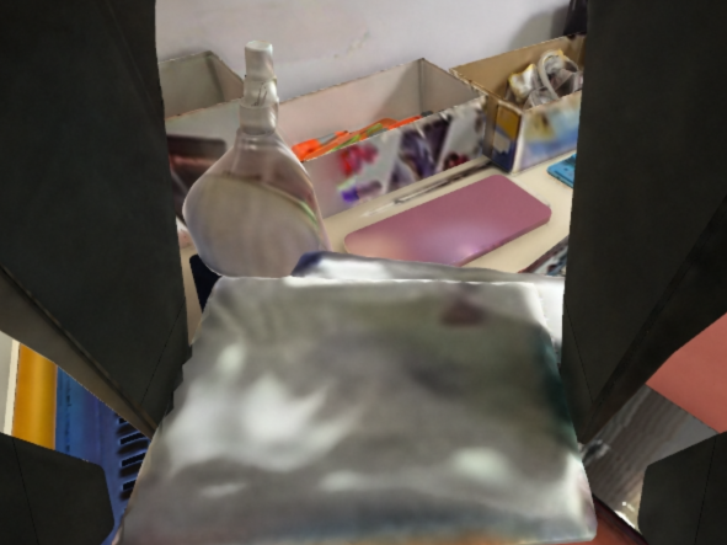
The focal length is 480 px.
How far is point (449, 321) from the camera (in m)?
0.10
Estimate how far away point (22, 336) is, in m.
0.06
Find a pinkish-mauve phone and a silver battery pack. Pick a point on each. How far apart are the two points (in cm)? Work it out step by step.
Pinkish-mauve phone: pixel (492, 224), depth ≈ 36.4 cm
Silver battery pack: pixel (413, 357), depth ≈ 9.4 cm
Difference across the image ≈ 10.4 cm
Depth difference = 36.4 - 9.4 = 27.0 cm
Distance = sqrt(difference across the image^2 + depth difference^2) = sqrt(10.4^2 + 27.0^2) = 28.9 cm
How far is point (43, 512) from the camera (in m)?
0.06
